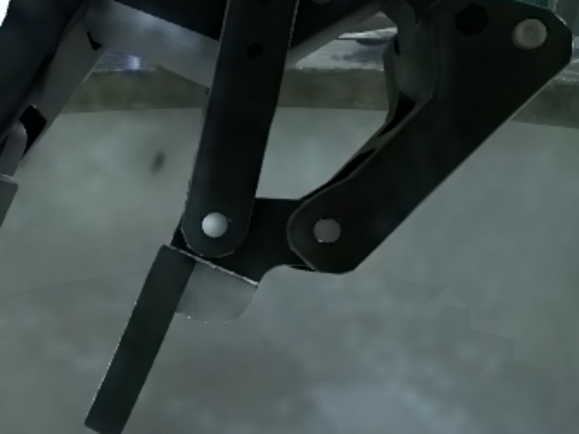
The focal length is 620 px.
What depth does the camera see the spot at [40, 303] at? Use mm. Return JSON. Answer: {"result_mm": 249}
the spot at [47, 208] further than 600 mm from cam
Return JSON. Answer: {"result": false}
How far apart are the spot at [19, 419] and the spot at [47, 208] in real space, point to point? Use mm. Return JSON. Answer: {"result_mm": 95}
What's nearer the camera in this picture, the spot at [89, 256] or the spot at [19, 419]? Return JSON. Answer: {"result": "spot at [19, 419]"}
How far is the spot at [102, 213] from where the picture was taken? Use mm. Return JSON. Answer: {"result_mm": 278}
Can you tell how far the spot at [462, 331] is from the camera? Use mm. Return JSON. Answer: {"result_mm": 280}
